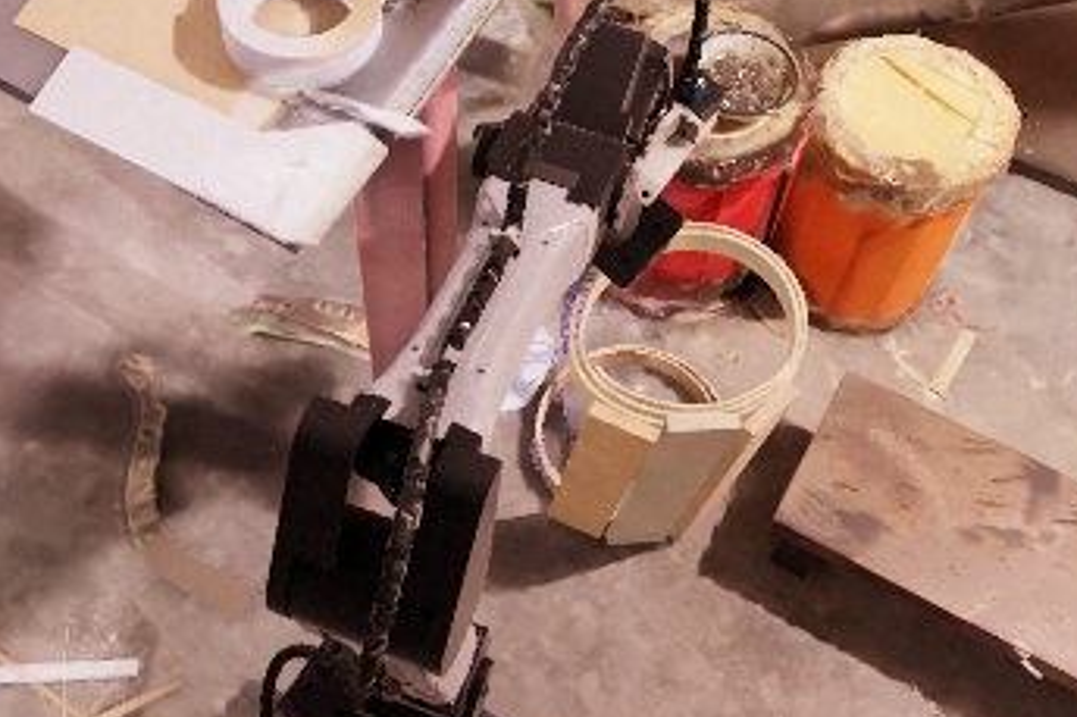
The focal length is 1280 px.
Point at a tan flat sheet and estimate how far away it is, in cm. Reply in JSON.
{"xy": [151, 1], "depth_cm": 72.2}
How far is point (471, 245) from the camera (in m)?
0.648
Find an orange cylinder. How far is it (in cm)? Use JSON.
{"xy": [853, 273], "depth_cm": 120.4}
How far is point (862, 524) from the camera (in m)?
1.072
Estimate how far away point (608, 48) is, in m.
0.747
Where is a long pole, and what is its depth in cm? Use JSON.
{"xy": [824, 17], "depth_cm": 128.2}
